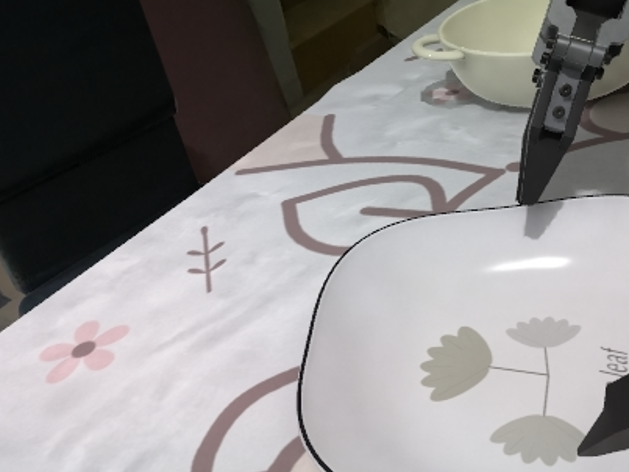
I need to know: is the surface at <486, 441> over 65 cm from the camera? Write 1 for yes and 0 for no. 0
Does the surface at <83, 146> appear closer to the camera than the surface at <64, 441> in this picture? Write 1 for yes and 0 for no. 0
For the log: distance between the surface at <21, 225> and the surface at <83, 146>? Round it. roughly 15 cm
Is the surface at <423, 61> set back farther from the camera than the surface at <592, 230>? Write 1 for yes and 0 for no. 1
